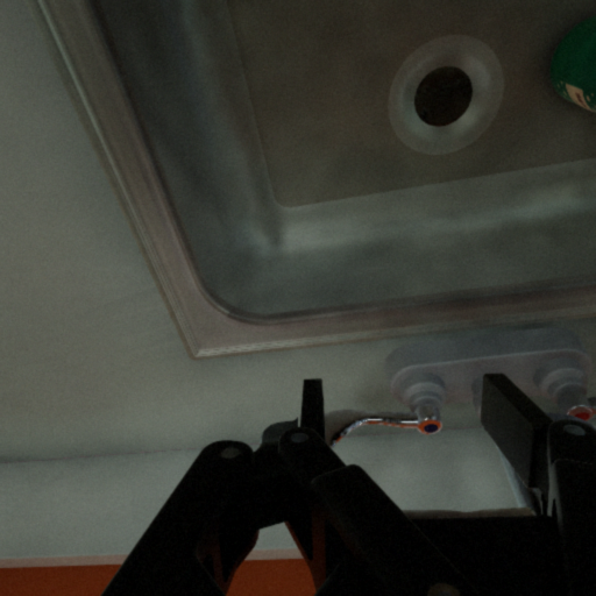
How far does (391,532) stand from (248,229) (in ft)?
1.172

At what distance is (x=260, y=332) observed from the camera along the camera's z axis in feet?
1.170

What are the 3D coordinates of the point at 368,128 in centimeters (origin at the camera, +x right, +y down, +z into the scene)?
(6.0, -14.3, 36.7)

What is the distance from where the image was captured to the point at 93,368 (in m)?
0.394

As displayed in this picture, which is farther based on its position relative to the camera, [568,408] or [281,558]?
[281,558]

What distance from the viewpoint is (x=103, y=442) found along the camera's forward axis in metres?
0.460

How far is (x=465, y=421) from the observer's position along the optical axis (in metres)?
0.407

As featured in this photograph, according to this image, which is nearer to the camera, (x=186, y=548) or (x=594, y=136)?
(x=186, y=548)

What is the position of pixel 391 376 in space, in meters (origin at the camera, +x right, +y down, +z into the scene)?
(0.075, 0.063, 0.347)

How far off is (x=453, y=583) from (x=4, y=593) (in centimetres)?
48.6

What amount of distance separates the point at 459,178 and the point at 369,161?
0.082 meters

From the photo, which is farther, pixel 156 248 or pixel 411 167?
pixel 411 167

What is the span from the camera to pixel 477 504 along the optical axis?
353 millimetres

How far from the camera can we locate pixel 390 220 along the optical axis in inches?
15.91

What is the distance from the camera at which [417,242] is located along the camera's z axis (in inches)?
15.48

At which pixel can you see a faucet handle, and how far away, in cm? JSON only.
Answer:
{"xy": [432, 420], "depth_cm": 31.0}

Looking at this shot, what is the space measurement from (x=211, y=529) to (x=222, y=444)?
0.085 feet

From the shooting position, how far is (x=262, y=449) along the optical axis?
0.122 m
